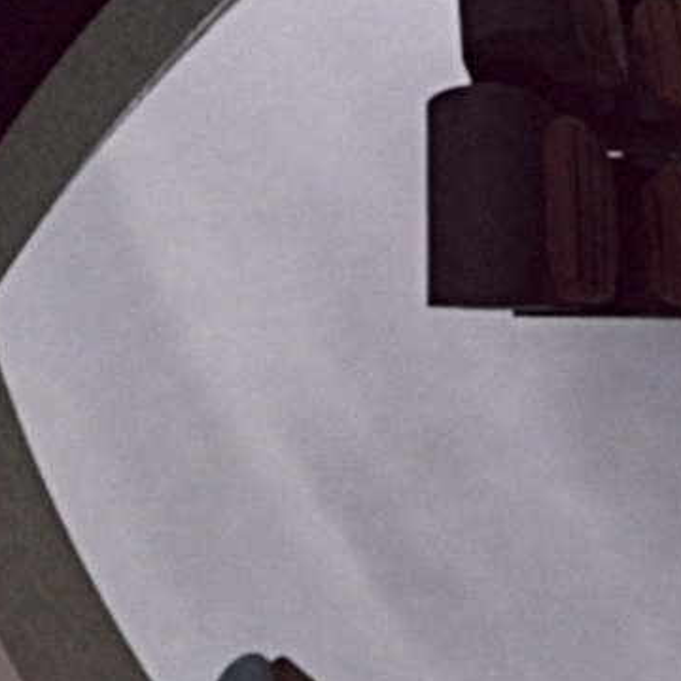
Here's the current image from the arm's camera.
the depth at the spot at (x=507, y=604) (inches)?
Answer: roughly 6.5 in
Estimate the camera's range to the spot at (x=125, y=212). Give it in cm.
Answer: roughly 23.4 cm
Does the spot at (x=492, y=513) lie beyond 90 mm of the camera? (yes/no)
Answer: yes
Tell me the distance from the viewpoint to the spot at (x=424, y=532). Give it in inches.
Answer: roughly 7.0 in
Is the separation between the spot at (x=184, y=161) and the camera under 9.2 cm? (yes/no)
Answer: no
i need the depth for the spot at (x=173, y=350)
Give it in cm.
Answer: roughly 22.2 cm
